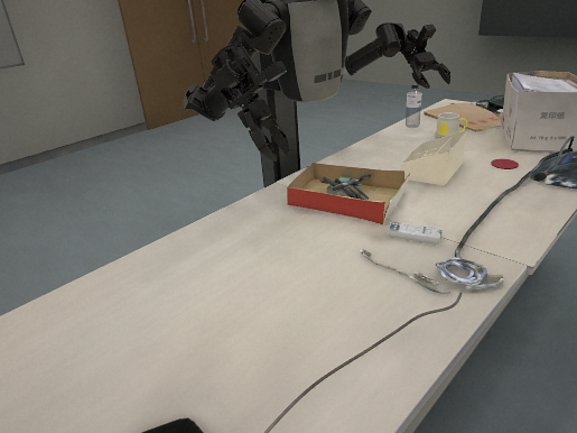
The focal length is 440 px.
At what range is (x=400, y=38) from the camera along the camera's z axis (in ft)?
5.999

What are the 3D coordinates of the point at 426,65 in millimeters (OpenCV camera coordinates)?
(550, -601, 1764)

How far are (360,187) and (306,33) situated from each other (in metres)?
0.528

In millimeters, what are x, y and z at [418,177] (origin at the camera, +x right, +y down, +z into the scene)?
(448, -133, 1525)

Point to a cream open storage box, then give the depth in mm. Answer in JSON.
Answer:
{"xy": [433, 167], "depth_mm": 1480}

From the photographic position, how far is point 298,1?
1344 mm

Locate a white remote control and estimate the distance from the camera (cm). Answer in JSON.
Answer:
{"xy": [396, 228], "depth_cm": 122.3}

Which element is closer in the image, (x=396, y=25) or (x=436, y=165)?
(x=436, y=165)

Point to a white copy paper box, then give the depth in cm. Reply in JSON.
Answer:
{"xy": [542, 97], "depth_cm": 159.2}

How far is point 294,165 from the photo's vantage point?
1.868 metres

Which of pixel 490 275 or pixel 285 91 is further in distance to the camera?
pixel 285 91

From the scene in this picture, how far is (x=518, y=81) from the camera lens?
1.738m

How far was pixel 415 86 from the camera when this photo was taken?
1.964 m

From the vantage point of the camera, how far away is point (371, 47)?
1.798 meters

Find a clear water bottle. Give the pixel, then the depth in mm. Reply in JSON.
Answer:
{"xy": [416, 97], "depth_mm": 1968}

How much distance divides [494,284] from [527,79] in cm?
114.3

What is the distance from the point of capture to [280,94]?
169.3 centimetres

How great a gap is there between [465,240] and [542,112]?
2.566 ft

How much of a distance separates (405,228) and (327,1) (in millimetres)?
756

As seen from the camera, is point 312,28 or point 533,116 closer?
point 312,28

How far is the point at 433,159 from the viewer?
4.813 ft
